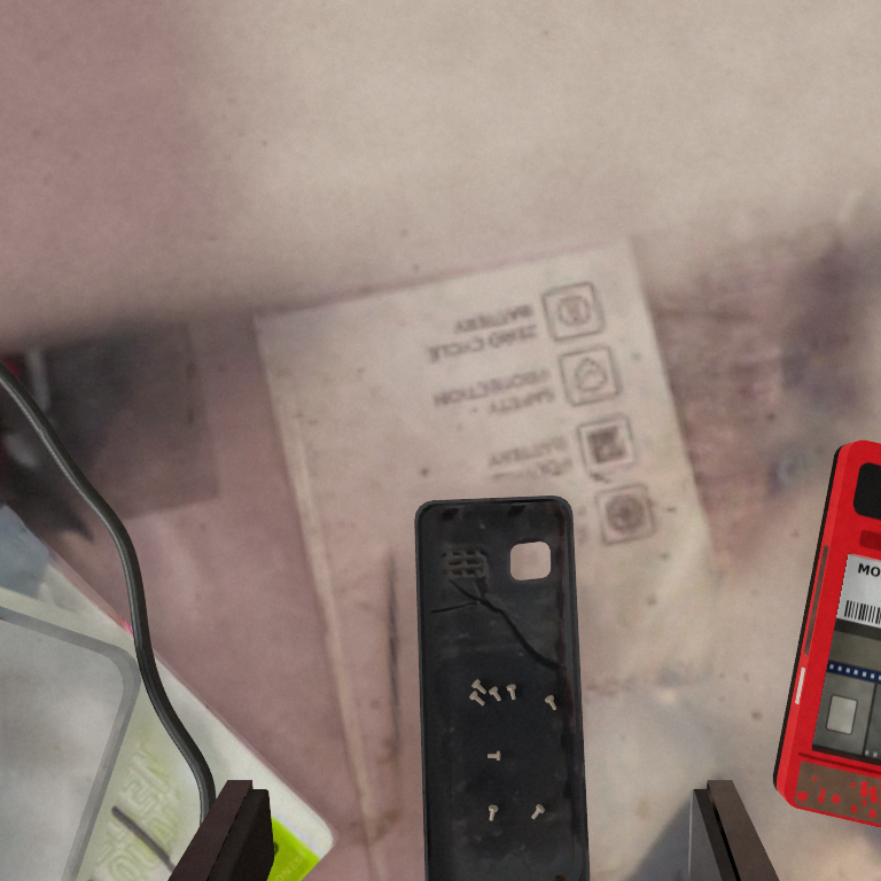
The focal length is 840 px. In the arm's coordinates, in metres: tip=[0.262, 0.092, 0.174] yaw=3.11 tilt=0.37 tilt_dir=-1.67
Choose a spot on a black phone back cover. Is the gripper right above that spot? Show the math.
Black phone back cover: at (469, 574)
Spot straight below the gripper: (486, 681)
Gap right in the image ≈ -0.005 m
Gap up in the image ≈ 0.033 m
Image right, in the arm's axes = (cos(yaw), sin(yaw)) = (cos(3.11), sin(3.11)) = (-1.000, 0.032)
Image up, in the arm's axes = (-sin(yaw), cos(yaw)) = (-0.032, -1.000)
Move = gap right × image right + gap up × image up = -0.005 × (-1.000, 0.032) + 0.033 × (-0.032, -1.000) = (0.004, -0.033) m
Goal = tip + move = (0.262, 0.092) + (0.004, -0.033) = (0.266, 0.059) m
Distance to move = √(0.004² + (-0.033)²) = 0.033 m
Lined up (within 0.02 m)? 0.033 ≥ 0.02, so no
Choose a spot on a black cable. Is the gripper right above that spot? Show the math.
Black cable: at (149, 663)
Spot straight below the gripper: (486, 681)
Gap right in the image ≈ -0.100 m
Gap up in the image ≈ 0.008 m
Image right, in the arm's axes = (cos(yaw), sin(yaw)) = (cos(3.11), sin(3.11)) = (-1.000, 0.032)
Image up, in the arm's axes = (-sin(yaw), cos(yaw)) = (-0.032, -1.000)
Move = gap right × image right + gap up × image up = -0.100 × (-1.000, 0.032) + 0.008 × (-0.032, -1.000) = (0.100, -0.011) m
Goal = tip + move = (0.262, 0.092) + (0.100, -0.011) = (0.362, 0.081) m
Distance to move = √(0.100² + (-0.011)²) = 0.101 m
Lined up (within 0.02 m)? 0.101 ≥ 0.02, so no
